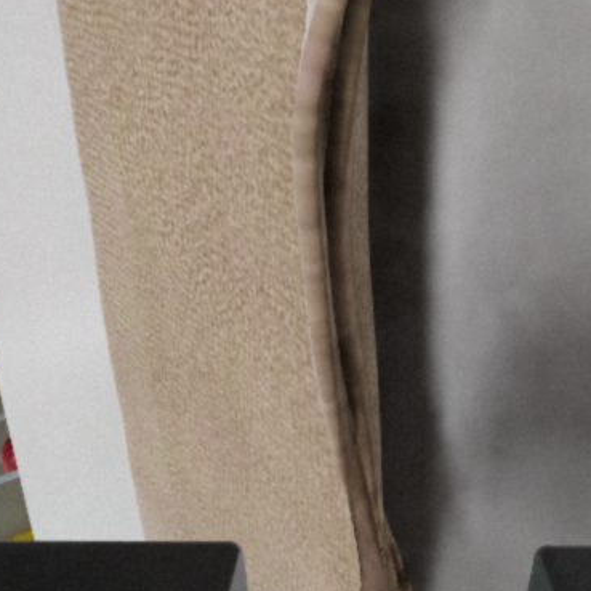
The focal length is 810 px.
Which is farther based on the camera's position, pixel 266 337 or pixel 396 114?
pixel 266 337

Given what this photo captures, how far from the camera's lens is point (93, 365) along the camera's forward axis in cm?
36.4

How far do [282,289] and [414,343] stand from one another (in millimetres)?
32

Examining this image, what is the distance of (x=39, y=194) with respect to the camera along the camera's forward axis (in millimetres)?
354

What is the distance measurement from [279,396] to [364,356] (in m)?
0.06

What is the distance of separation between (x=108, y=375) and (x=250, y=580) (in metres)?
0.13

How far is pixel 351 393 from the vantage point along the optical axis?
0.436 feet

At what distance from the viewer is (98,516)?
0.44m

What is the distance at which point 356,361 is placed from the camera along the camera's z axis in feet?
0.43

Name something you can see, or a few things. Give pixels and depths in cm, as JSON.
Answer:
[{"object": "long tan towel", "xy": [252, 447], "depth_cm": 21.9}]

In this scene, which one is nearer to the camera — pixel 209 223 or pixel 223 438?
pixel 209 223

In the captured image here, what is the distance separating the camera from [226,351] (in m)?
0.21

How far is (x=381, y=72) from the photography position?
0.15m

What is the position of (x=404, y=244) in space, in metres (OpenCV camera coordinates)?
(0.021, -0.010, 0.158)

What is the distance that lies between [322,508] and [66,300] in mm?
208

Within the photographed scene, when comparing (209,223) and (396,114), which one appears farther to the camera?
(209,223)

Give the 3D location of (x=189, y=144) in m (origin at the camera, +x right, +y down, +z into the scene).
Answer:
(-0.025, -0.035, 0.190)

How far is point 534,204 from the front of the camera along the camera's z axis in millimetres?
127
